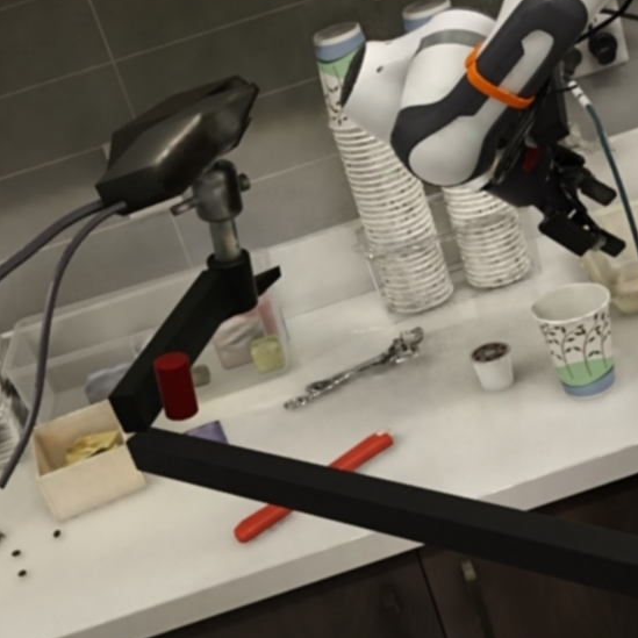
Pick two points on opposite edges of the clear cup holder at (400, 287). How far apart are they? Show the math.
True span ≈ 22.3 cm
Edges: (372, 277), (531, 223)
Span in the image = sqrt((531 - 372)^2 + (277 - 223)^2) = 168 px
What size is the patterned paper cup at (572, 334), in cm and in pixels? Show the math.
True span ≈ 13.3 cm
Edges: (569, 284), (577, 400)
Span in the image = sqrt((577 - 569)^2 + (400 - 284)^2) = 116 px
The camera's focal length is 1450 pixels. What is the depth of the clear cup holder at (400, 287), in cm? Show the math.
Distance = focal length * true span / span in the image = 1450 * 22.3 / 168 = 192.5 cm
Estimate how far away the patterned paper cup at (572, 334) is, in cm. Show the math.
Distance = focal length * true span / span in the image = 1450 * 13.3 / 116 = 166.2 cm
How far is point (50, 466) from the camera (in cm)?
183.1
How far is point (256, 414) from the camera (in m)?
1.823
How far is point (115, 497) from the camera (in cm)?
172.6
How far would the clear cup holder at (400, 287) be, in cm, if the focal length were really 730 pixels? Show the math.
Distance = focal length * true span / span in the image = 730 * 22.3 / 168 = 96.9 cm
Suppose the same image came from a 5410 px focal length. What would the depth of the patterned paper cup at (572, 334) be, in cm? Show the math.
Distance = focal length * true span / span in the image = 5410 * 13.3 / 116 = 620.3 cm
